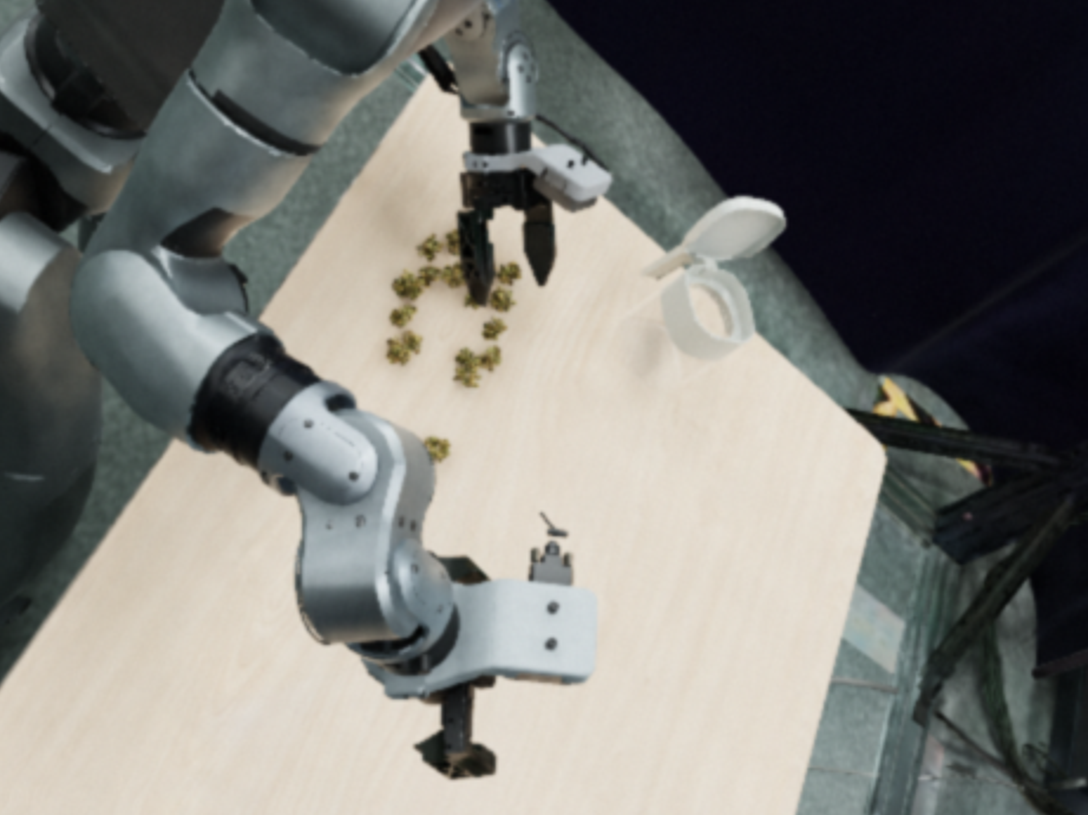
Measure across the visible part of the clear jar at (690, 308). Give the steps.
Physical span ≈ 18.7 cm
Endpoints: (623, 366), (783, 229)
Apparent span = √((783 − 623)² + (366 − 229)²) = 211 px
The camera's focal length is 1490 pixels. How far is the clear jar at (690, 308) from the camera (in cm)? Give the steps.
Distance from the camera = focal length × physical span ÷ apparent span = 1490 × 18.7 ÷ 211 = 132.1 cm
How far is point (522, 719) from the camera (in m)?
1.141
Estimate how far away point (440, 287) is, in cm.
124.2
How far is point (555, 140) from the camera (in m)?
2.343
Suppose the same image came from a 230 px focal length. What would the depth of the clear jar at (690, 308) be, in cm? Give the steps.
Distance from the camera = focal length × physical span ÷ apparent span = 230 × 18.7 ÷ 211 = 20.4 cm
